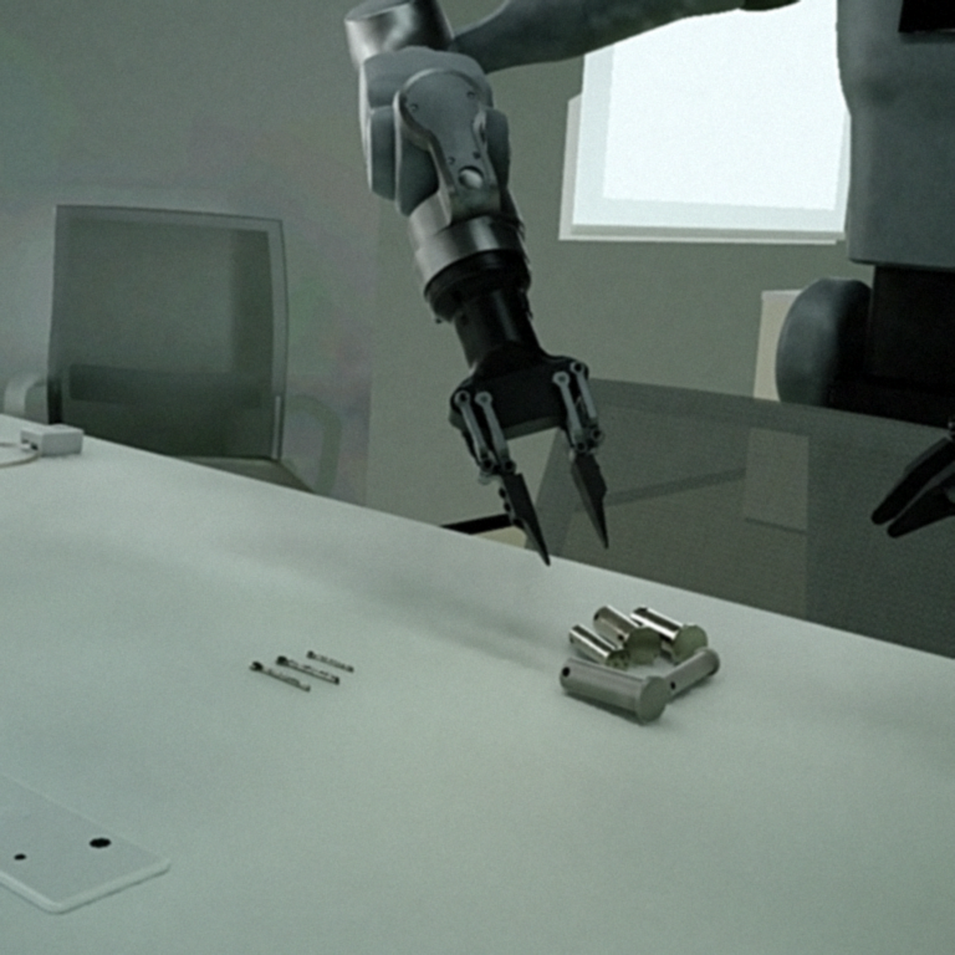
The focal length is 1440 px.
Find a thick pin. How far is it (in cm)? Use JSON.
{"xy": [648, 709], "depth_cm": 81.5}
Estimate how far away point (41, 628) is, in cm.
91.5
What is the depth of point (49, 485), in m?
1.316
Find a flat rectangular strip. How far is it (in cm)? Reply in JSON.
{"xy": [40, 858], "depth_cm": 60.7}
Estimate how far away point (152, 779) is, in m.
0.701
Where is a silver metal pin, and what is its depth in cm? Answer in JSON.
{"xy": [588, 645], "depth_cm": 91.7}
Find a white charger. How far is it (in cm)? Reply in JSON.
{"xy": [59, 445], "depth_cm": 144.3}
